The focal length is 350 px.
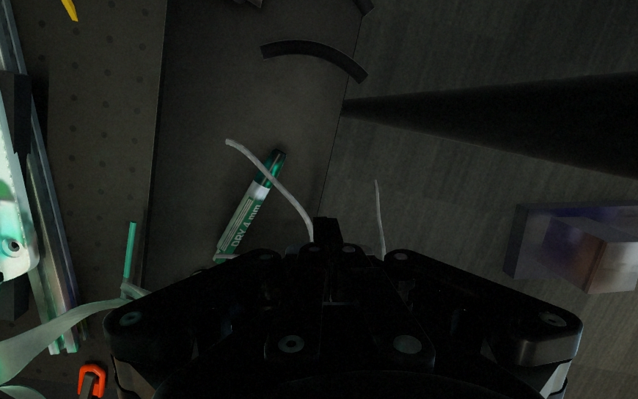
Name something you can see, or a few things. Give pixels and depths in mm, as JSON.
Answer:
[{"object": "pencil", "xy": [69, 3], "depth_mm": 266}, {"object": "green marker", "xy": [251, 203], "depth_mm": 315}]

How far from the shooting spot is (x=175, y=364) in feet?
0.283

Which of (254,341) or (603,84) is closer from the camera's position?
(254,341)

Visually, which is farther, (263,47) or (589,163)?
(263,47)

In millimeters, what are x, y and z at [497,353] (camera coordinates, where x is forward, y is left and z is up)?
(90, -45, -39)

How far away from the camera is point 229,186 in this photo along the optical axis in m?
0.327

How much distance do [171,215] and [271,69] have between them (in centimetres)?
16.3

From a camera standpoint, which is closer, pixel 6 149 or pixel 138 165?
pixel 6 149

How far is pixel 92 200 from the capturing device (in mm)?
307

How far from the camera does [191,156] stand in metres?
0.317

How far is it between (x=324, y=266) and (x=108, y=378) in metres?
0.365

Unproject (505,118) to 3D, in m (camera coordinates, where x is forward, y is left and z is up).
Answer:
(0.159, -0.082, 0.036)

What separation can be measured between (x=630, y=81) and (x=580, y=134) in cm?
1.8

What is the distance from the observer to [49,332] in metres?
0.218

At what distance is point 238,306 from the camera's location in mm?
123

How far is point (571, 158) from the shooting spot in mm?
129

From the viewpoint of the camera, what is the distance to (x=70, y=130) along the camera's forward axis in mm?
291

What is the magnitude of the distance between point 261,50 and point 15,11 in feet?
0.620
